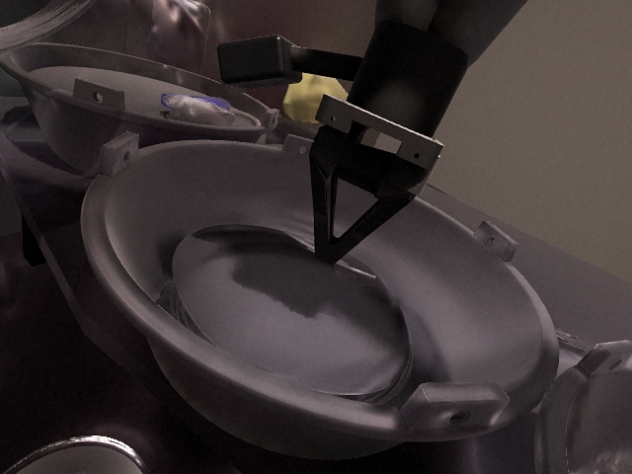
sensor-to-point at (x=184, y=367) distance:
8.7 inches
sensor-to-point at (x=455, y=386) distance:
7.0 inches
sensor-to-point at (x=571, y=472) distance:
11.1 inches
sensor-to-point at (x=343, y=390) distance:
9.1 inches
sensor-to-point at (x=170, y=138) distance:
18.7 inches
sensor-to-point at (x=185, y=25) distance:
30.7 inches
the point at (x=362, y=406) depth from viewpoint:
7.0 inches
